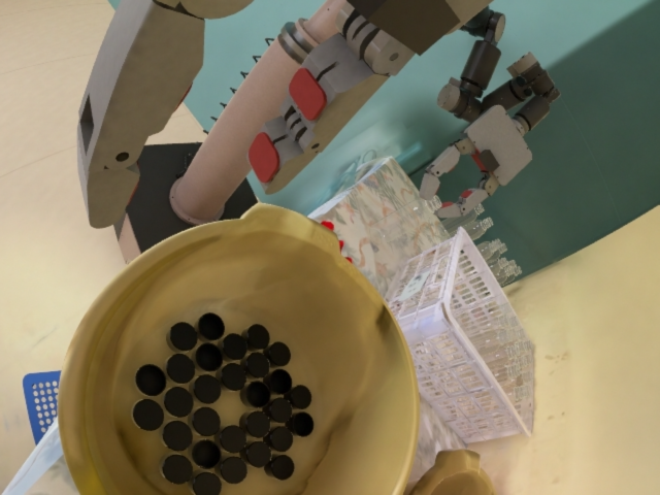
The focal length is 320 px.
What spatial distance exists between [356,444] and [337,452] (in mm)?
28

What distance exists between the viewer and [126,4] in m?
0.067

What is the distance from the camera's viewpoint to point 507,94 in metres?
0.625

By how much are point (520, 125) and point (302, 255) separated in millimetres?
549

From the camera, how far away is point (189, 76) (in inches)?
3.52

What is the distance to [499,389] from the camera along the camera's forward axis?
0.497m

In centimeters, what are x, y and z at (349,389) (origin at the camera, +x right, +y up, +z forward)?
(2.6, -19.6, 40.9)

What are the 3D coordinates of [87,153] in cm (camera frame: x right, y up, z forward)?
(-9.6, 3.7, 9.6)

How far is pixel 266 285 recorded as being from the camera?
397 mm

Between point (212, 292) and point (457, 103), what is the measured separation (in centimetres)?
73.9

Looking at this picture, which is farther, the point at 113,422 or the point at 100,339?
the point at 113,422

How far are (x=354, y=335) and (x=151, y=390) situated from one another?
26.5 cm

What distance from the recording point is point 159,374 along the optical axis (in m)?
0.308

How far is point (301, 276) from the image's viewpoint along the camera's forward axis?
0.387 m

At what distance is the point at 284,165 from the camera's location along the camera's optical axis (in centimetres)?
20.1

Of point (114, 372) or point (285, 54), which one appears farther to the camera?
point (285, 54)

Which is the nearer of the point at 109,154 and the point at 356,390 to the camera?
the point at 109,154
